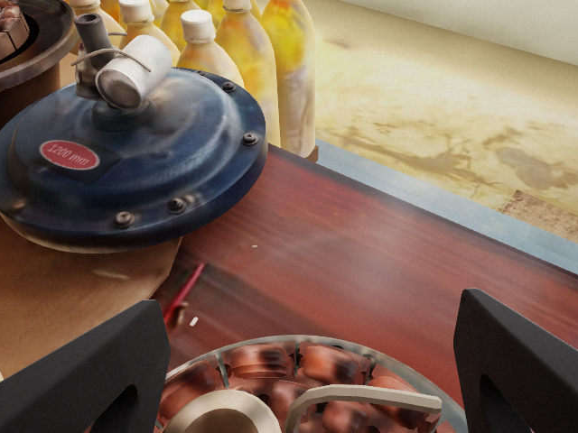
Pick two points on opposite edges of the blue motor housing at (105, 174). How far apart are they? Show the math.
Physical size ≈ 18.1 cm
Edge pixels: (28, 239), (224, 78)
Size in the image = √((224 − 28)² + (239 − 78)²) = 254 px
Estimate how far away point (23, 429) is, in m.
0.048
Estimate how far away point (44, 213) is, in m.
0.258
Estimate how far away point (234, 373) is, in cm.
15.4
